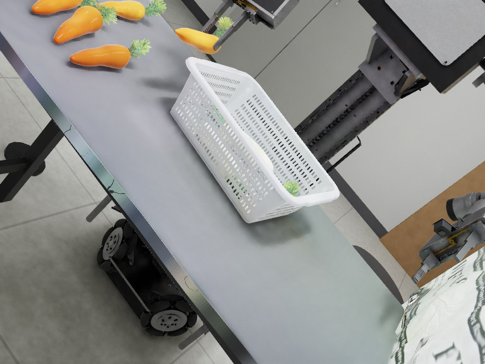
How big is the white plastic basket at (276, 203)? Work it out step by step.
Actual span ~ 33.1 cm
Edges: (185, 64), (296, 210)
Apparent span = sqrt((296 - 185)**2 + (210 - 64)**2) = 183 px
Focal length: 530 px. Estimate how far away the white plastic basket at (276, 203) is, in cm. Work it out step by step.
Distance = focal length * actual span / apparent span = 530 * 33.1 / 183 = 95.9 cm
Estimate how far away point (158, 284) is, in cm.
161.6
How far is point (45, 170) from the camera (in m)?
1.804
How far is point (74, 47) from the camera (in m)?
0.906
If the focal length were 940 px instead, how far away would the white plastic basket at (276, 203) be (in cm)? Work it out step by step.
Distance = focal length * actual span / apparent span = 940 * 33.1 / 183 = 170.0 cm
